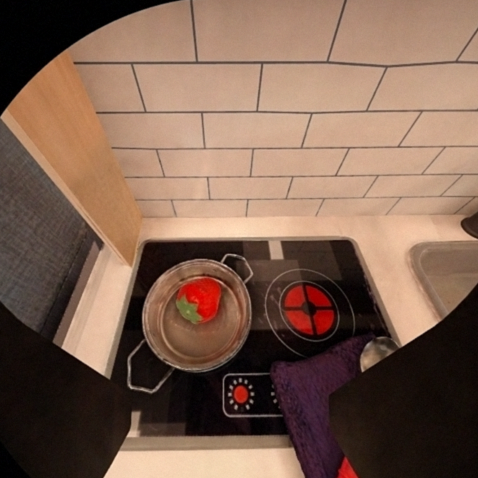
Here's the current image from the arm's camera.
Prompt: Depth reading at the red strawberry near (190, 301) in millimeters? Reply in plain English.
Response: Around 201 mm.

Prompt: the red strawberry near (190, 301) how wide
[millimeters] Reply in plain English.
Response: That'd be about 42 mm.

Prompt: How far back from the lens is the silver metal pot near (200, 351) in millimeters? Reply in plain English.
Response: 210 mm from the camera.

